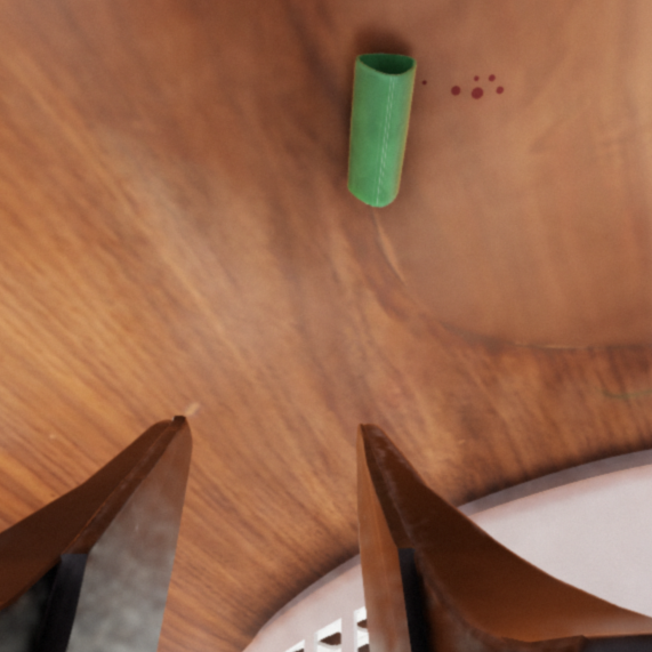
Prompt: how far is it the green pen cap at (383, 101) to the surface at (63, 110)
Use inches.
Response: Somewhere around 2.7 inches.

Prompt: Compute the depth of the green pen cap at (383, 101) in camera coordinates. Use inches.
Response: 5.1 inches.

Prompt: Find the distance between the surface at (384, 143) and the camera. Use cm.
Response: It's roughly 13.4 centimetres from the lens.

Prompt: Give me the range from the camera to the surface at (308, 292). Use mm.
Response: That's 177 millimetres.

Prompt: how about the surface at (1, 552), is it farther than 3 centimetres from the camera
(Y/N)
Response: Y

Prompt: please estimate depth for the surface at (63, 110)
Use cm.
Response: The camera is 14.1 centimetres from the surface at (63, 110).

